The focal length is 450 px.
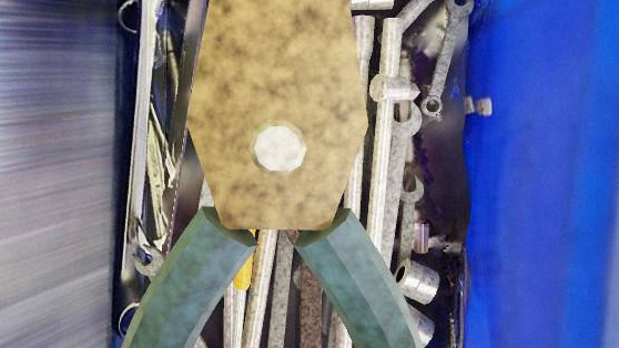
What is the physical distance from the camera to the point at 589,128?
21.4cm

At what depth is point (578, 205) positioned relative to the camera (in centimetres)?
21.9

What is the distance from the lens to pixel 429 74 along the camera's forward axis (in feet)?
1.080

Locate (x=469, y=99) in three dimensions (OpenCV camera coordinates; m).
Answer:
(0.119, -0.056, 0.341)

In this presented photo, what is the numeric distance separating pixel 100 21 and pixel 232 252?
281 millimetres

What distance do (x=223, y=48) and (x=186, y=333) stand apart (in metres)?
0.048

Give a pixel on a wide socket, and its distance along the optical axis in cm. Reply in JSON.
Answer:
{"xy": [422, 280], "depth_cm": 31.7}

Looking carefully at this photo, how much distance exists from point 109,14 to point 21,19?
0.108 metres

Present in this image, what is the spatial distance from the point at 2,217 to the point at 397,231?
24.9cm

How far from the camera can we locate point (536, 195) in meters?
0.258

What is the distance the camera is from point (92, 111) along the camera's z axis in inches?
11.61

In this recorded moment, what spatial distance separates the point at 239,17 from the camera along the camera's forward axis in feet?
0.233

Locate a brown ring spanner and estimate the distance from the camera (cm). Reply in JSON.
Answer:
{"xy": [308, 328], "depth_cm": 33.2}

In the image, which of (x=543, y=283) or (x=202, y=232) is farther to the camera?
(x=543, y=283)

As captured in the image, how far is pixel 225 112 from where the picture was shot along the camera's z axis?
7.3 centimetres

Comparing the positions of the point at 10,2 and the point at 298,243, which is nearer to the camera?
the point at 298,243

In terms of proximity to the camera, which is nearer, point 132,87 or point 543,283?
point 543,283

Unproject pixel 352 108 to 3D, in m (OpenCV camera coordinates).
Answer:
(0.007, -0.011, 0.075)

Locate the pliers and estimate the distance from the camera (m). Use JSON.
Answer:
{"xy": [290, 40], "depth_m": 0.072}

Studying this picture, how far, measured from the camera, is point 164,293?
7.5 cm
